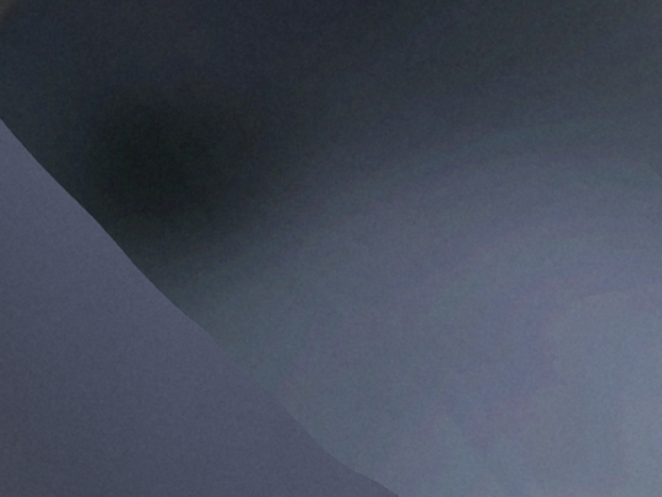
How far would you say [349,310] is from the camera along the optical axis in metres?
0.415

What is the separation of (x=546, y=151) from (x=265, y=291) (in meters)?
0.040

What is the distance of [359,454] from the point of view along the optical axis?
1.322 ft

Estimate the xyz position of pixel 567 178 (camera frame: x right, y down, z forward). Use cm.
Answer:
(2.4, -0.7, 43.9)

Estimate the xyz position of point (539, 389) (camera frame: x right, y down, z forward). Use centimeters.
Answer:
(2.0, 1.3, 40.8)

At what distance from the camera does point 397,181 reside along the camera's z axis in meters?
0.434

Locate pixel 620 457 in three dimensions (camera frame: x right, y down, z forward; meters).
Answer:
(0.027, 0.020, 0.404)

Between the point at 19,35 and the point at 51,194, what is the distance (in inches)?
0.87

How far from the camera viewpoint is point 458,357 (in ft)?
1.343

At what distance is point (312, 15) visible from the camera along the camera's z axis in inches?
17.89

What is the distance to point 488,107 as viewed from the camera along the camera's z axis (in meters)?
0.446

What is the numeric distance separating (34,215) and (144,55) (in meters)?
0.022

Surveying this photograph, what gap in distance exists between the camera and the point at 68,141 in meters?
0.436

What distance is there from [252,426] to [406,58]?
0.187 ft

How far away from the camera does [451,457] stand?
400 millimetres

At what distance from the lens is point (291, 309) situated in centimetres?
41.6

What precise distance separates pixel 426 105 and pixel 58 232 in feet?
0.138

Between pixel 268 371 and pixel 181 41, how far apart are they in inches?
1.96
